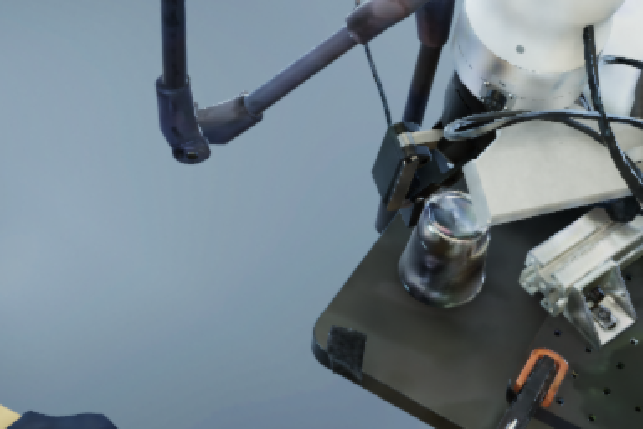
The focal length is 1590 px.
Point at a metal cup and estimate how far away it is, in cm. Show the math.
Location: (447, 277)
Opposite edges: (411, 231), (485, 266)
Span in pixels = sqrt((485 - 411)^2 + (266 - 231)^2) = 82 px
Actual span ≈ 5.9 cm
Depth = focal length * actual span / span in pixels = 1590 * 5.9 / 82 = 114.4 cm
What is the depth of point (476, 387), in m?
1.12
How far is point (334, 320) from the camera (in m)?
1.14
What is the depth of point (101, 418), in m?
1.16
